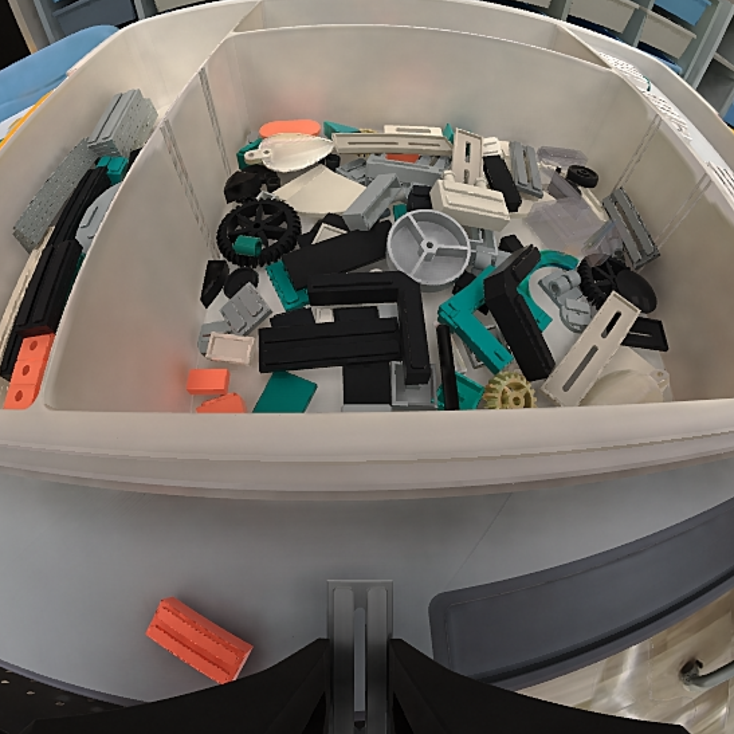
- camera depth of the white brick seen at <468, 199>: 147 mm
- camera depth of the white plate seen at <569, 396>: 134 mm
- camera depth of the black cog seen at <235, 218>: 161 mm
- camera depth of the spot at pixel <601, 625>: 113 mm
